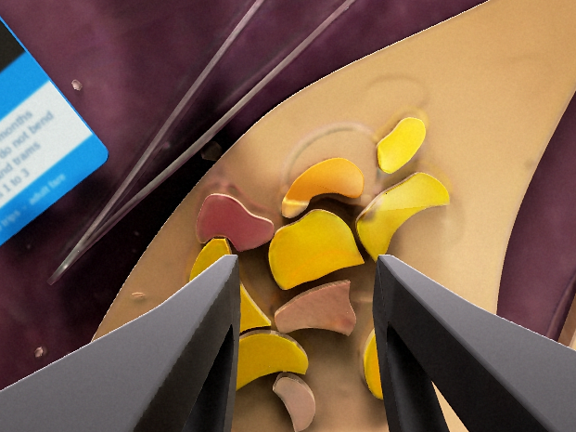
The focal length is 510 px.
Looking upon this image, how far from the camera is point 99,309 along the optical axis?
0.155 m

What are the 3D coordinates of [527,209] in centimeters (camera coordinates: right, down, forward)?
(7.1, -0.2, 15.1)

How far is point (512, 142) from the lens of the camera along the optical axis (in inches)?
5.55

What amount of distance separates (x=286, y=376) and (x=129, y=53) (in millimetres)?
102

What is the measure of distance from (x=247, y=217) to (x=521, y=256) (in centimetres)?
8.4

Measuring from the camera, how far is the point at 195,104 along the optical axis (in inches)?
5.73

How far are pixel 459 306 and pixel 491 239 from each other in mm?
84

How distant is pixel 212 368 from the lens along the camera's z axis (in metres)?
0.090

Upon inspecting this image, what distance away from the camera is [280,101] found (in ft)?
0.477

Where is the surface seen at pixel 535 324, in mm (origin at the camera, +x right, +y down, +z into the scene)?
(76, 33, 157)

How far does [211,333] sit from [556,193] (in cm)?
12.2

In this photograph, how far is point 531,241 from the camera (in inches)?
6.01

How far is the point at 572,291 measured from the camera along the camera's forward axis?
0.155 m

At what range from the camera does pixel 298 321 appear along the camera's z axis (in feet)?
0.475
